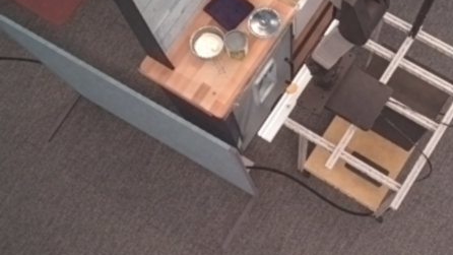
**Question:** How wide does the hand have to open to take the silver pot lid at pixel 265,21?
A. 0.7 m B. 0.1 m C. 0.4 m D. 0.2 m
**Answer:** B. 0.1 m

